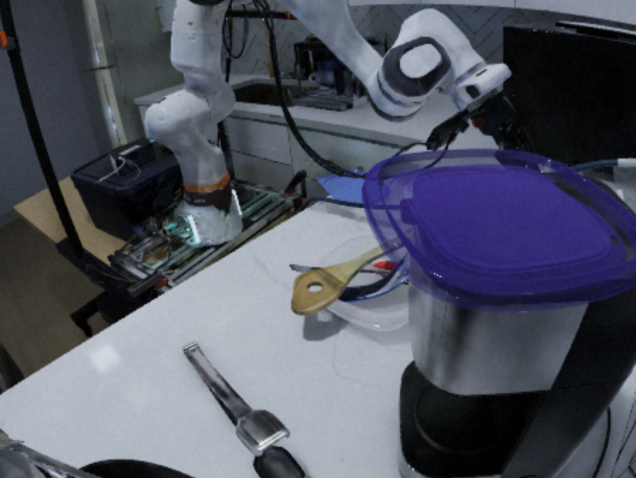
### How far is point (x=85, y=344) located from point (x=245, y=423)?
A. 62.3 inches
B. 13.1 inches
C. 28.6 inches
B

### From where this photo was taken, how far away is point (x=553, y=344)?
A. 7.6 inches
B. 1.4 inches
C. 4.3 inches
D. 2.5 inches
A

### Tell me if point (x=85, y=344) is farther away than the small black box @ (x=134, y=152).
A. Yes
B. No
B

### Does the purple lunch box lid @ (x=503, y=255) or the wooden utensil @ (x=332, y=277) sit farther from the camera?
A. the purple lunch box lid
B. the wooden utensil
B

### Camera distance of point (x=198, y=241)?
A. 55.1 inches
B. 39.1 inches
B

### Report the depth value at point (x=245, y=423).
A. 12.9 inches
B. 6.8 inches
A

### Q: distance between point (x=553, y=344) and the purple lunch box lid @ (x=503, y=255)?
A. 3.6 inches
B. 2.4 inches
B

### Distance of the small black box @ (x=134, y=152) relative to the wooden utensil @ (x=332, y=277)?
A. 5.3 inches
B. 9.5 inches
C. 30.8 inches
D. 17.1 inches
C

